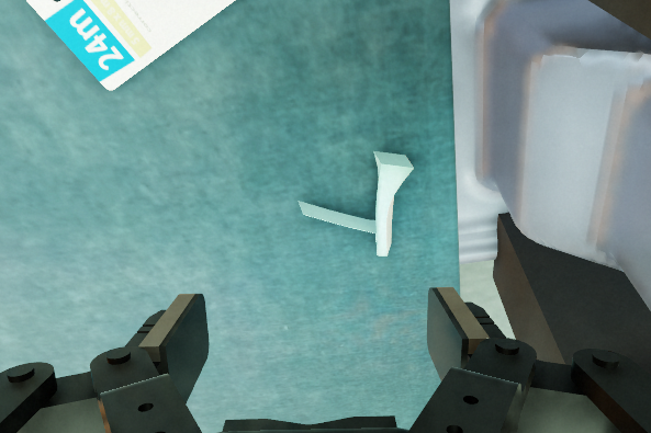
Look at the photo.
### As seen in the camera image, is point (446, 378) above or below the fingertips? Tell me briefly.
In the camera image, point (446, 378) is below the fingertips.

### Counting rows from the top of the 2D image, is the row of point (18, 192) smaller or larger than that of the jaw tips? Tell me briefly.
The row number is smaller for point (18, 192).

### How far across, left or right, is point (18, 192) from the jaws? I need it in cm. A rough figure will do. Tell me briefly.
Roughly 21 cm to the left.

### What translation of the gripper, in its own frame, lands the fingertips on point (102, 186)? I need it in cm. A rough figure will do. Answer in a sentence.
Head 15 cm to the left, 1 cm up and 19 cm forward.

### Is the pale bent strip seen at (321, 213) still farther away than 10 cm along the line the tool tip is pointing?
yes

